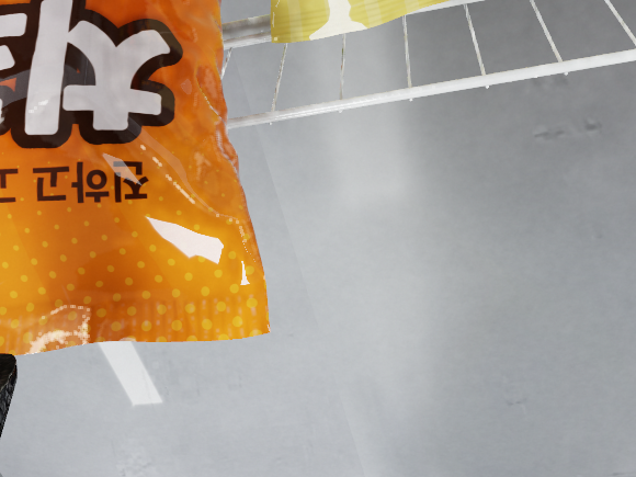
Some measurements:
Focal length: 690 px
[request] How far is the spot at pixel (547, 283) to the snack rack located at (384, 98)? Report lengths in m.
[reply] 1.46
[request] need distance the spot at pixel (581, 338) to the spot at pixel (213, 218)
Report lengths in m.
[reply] 1.68
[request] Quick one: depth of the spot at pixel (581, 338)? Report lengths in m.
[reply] 1.71
